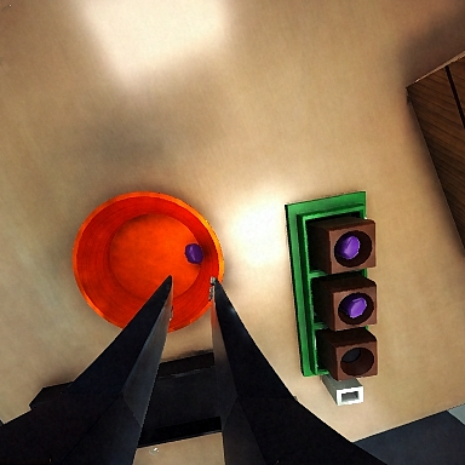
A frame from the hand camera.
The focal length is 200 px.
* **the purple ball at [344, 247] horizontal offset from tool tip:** Right by 0.09m
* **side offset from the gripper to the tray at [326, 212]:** Right by 0.09m
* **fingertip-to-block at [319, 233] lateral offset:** Right by 0.08m
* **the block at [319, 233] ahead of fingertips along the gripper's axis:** 0.03m
